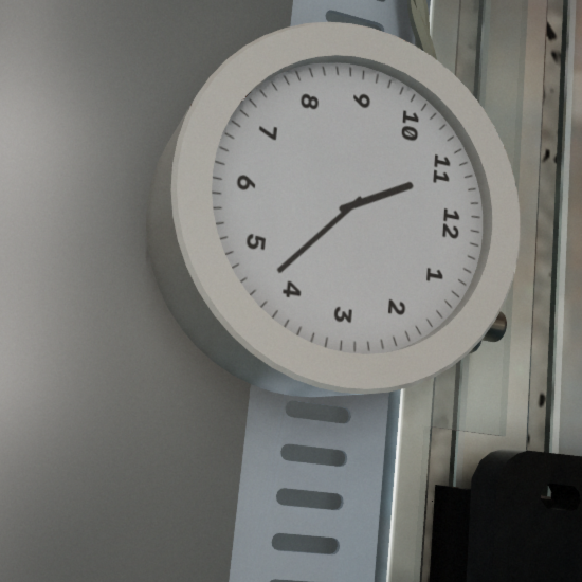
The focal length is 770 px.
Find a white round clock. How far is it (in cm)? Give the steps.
Position in the image: (299, 233)
Edges: (333, 22), (333, 395)
Apparent size = 395 - 22 = 373 px
Physical size ≈ 8.3 cm
Distance from the camera = focal length * physical size / apparent size = 770 * 8.3 / 373 = 17.1 cm
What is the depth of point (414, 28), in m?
0.21
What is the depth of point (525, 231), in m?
0.22
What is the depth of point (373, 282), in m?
0.17
